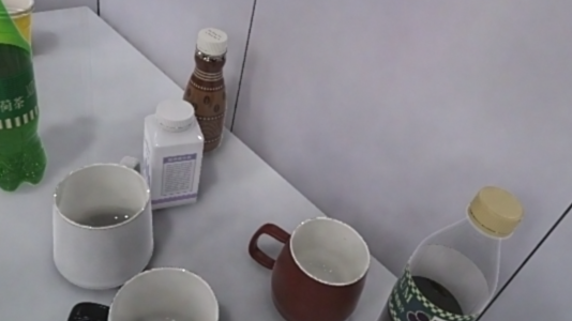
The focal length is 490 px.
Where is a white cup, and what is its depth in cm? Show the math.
Location: (99, 257)
Endpoints: (103, 162), (103, 288)
Span in pixels = 288 − 162 = 126 px
Actual span ≈ 12.0 cm
Distance from the camera = focal length × actual span ÷ span in pixels = 490 × 12.0 ÷ 126 = 46.7 cm
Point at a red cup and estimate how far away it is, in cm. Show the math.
Location: (315, 253)
Endpoints: (269, 290), (366, 244)
Span in pixels = √((366 − 269)² + (290 − 244)²) = 107 px
Actual span ≈ 10.5 cm
Distance from the camera = focal length × actual span ÷ span in pixels = 490 × 10.5 ÷ 107 = 48.1 cm
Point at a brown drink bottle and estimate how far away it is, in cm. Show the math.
Location: (210, 80)
Endpoints: (184, 90), (226, 90)
Span in pixels = 226 − 184 = 42 px
Actual span ≈ 5.1 cm
Distance from the camera = focal length × actual span ÷ span in pixels = 490 × 5.1 ÷ 42 = 59.5 cm
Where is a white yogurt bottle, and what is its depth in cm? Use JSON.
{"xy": [168, 128], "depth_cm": 50.4}
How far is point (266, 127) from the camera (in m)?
0.649
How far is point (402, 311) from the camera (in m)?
0.371
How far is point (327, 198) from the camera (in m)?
0.607
